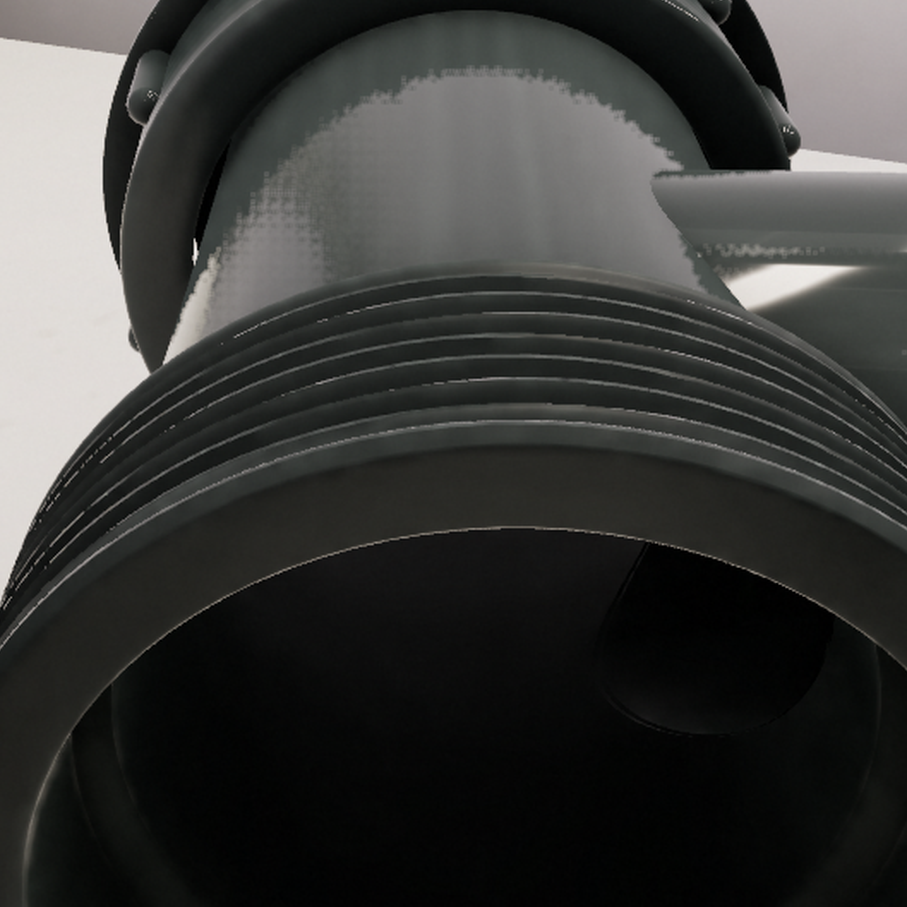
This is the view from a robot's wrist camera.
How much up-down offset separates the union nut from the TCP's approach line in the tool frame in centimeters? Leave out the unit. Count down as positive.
-4.0
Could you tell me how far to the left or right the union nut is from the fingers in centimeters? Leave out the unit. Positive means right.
-2.0
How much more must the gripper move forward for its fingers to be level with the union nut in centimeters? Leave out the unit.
4.7
